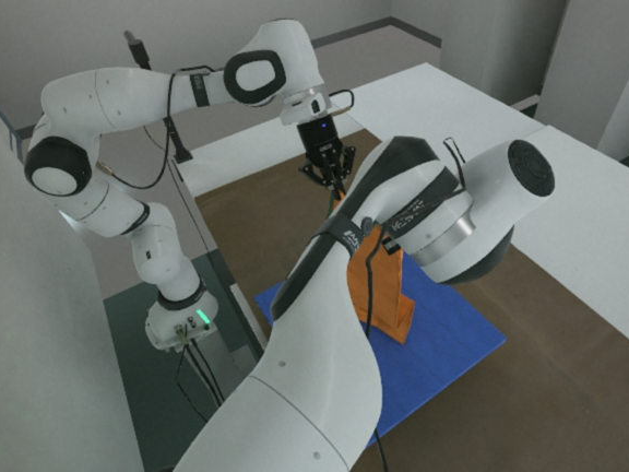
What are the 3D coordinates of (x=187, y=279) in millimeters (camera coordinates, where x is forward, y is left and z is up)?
(1169, 352, -120)

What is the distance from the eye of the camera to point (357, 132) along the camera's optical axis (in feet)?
5.79

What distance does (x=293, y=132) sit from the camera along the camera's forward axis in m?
1.82

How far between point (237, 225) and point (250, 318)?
1.282 ft

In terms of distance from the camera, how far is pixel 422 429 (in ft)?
3.00

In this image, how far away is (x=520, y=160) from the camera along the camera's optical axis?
1.333 feet

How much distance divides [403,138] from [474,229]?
12.2 cm

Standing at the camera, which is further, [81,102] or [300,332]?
[81,102]

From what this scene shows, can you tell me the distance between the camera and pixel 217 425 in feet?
0.98

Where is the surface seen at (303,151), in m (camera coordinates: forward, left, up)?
(1.715, 0.045, 0.355)

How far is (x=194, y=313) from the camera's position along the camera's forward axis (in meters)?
1.24

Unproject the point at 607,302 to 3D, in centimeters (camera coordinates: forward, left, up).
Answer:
(106.2, -80.8, -18.2)

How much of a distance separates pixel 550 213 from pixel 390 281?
0.83 m

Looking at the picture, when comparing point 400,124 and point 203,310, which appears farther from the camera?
point 400,124

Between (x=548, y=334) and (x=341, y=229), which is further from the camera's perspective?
(x=548, y=334)

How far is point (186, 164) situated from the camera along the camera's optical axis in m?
1.74

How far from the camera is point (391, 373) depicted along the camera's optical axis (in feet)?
3.03

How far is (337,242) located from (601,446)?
0.89 m

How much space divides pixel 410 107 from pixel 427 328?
121.4 cm

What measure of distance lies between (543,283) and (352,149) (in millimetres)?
719

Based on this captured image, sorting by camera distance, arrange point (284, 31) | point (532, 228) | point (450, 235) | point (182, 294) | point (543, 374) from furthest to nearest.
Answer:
point (532, 228), point (182, 294), point (543, 374), point (284, 31), point (450, 235)

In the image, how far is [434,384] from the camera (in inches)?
35.20

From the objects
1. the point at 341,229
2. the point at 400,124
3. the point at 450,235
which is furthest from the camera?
the point at 400,124
